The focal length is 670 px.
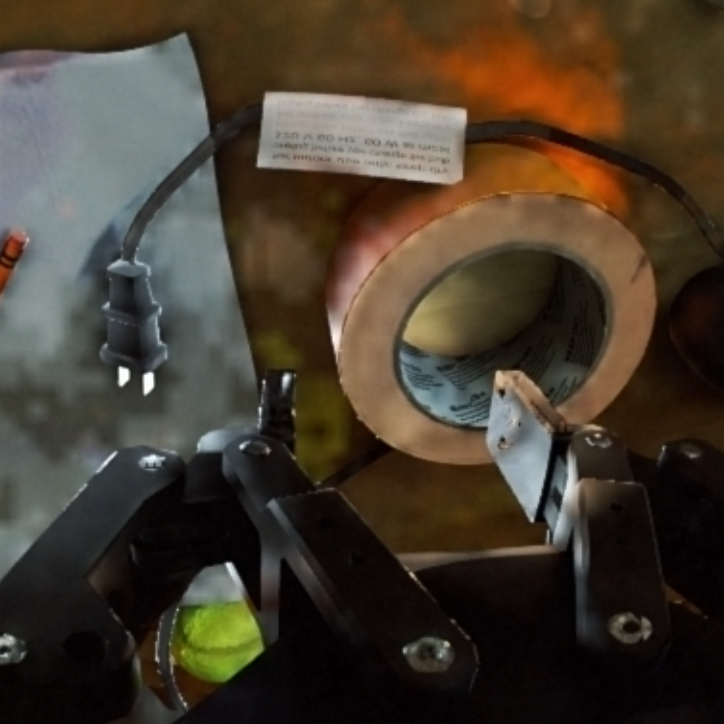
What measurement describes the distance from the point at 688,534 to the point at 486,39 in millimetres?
174

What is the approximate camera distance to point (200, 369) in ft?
0.94

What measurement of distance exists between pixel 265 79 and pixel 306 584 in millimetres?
184

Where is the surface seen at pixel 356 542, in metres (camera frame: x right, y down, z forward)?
(0.000, 0.024, 0.088)

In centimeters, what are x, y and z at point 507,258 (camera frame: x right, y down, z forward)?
(6.0, -4.2, 27.0)

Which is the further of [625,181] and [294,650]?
[625,181]

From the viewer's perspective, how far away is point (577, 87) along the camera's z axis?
0.23m

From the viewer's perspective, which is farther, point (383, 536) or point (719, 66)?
point (383, 536)

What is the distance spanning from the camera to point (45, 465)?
12.13 inches

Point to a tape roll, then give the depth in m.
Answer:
(392, 375), 0.236 m

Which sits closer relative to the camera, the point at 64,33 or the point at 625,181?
the point at 64,33

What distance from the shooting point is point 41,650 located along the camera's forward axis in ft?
0.22

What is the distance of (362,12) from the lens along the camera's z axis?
206 millimetres

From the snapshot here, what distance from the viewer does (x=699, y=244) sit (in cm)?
27.6

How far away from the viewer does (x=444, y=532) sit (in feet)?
1.22

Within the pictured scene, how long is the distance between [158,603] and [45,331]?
0.632ft

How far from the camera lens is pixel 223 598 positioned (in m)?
0.34

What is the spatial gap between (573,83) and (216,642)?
0.31 meters
